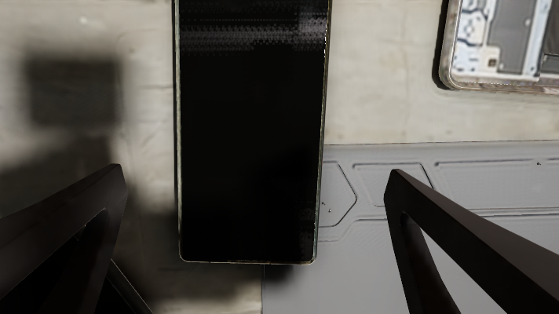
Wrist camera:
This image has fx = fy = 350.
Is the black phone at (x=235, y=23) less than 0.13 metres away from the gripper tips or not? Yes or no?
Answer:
yes
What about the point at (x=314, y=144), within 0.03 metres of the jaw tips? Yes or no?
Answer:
no
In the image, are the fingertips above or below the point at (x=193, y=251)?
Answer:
above
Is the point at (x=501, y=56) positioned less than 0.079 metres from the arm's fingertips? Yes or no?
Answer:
no
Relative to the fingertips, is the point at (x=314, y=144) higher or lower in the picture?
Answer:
higher
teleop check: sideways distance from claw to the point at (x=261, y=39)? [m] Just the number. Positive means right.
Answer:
0.001
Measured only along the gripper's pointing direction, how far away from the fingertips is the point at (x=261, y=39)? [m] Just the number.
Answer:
0.078
